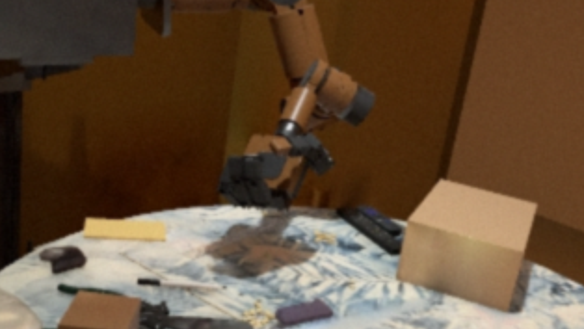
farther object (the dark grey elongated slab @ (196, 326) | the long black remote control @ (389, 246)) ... long black remote control
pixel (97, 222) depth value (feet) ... 5
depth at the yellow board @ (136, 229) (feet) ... 5
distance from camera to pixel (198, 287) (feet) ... 4
